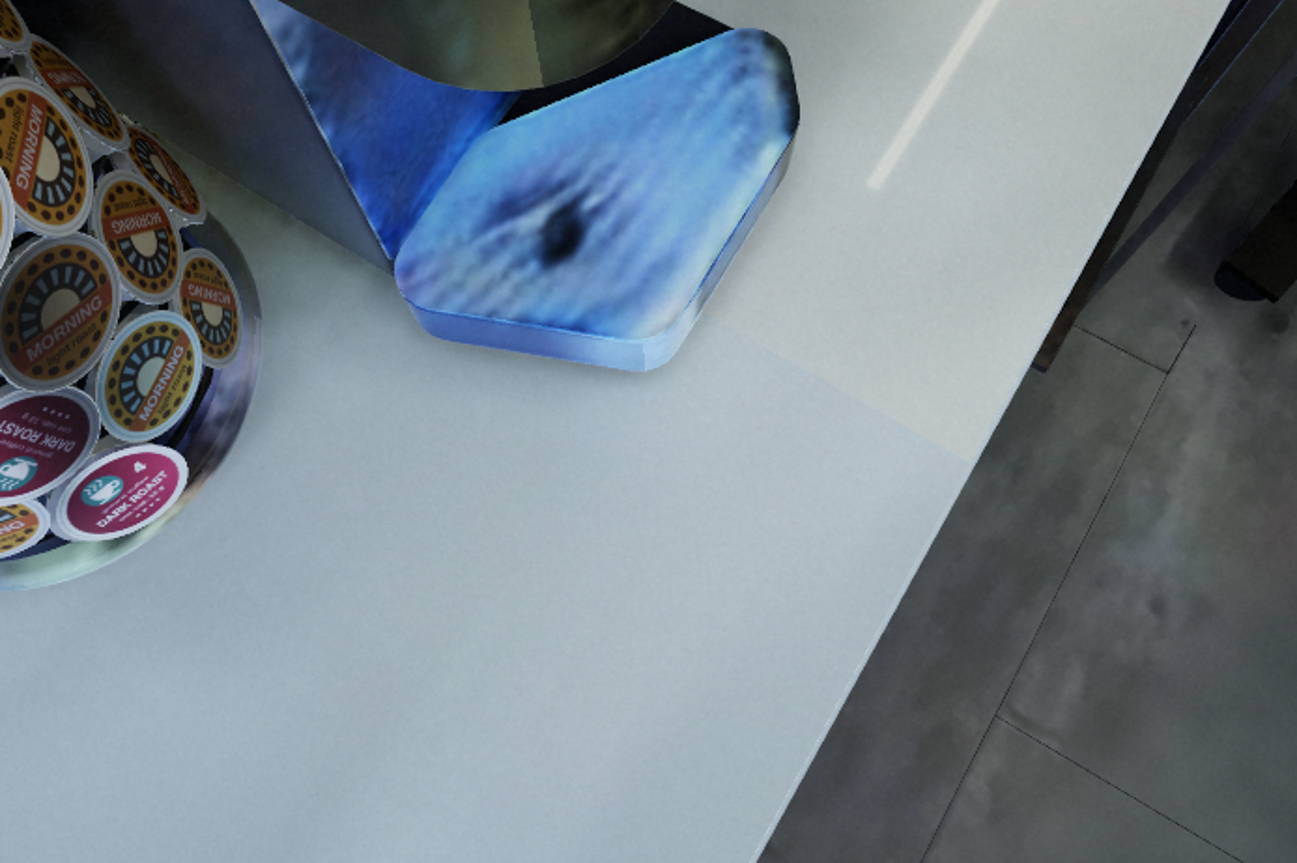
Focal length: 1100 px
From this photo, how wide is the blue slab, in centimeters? 11.9
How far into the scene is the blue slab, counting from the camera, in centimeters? 47.6
